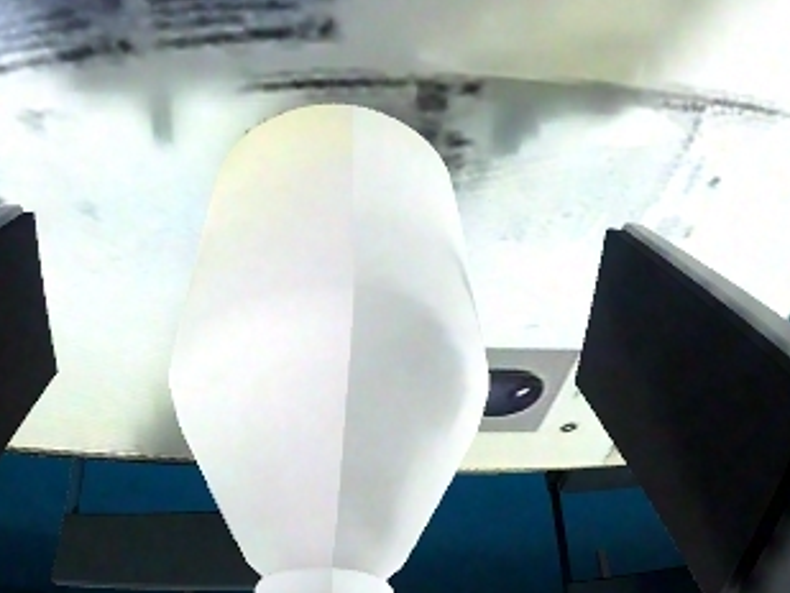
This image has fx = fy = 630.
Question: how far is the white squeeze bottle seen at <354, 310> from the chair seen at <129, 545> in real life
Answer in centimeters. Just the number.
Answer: 66.8

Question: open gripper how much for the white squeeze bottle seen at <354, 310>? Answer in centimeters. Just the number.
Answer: 6.4

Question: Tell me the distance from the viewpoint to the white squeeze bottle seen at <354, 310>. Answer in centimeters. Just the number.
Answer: 11.6

